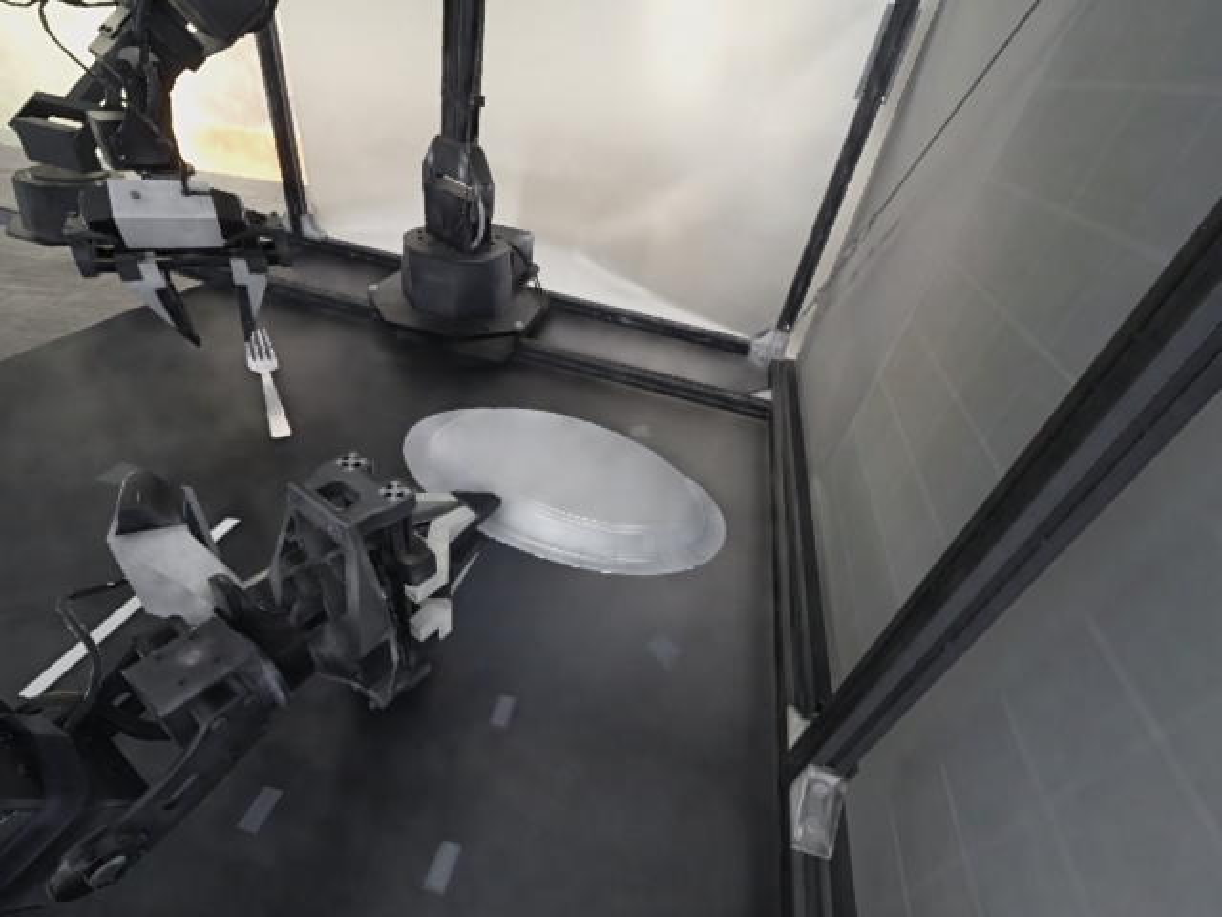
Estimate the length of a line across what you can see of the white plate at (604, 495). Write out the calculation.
True size ≈ 25.7 cm
Opposite edges: (406, 436), (723, 542)
Size in the image = sqrt((723 - 406)^2 + (542 - 436)^2) = 334 px
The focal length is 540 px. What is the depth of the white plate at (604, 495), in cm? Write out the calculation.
Distance from the camera = focal length * true size / size in the image = 540 * 25.7 / 334 = 41.6 cm
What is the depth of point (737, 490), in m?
0.538
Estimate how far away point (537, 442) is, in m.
0.447
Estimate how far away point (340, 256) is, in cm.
84.6
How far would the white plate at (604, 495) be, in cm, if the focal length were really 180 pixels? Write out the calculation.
Distance from the camera = focal length * true size / size in the image = 180 * 25.7 / 334 = 13.9 cm
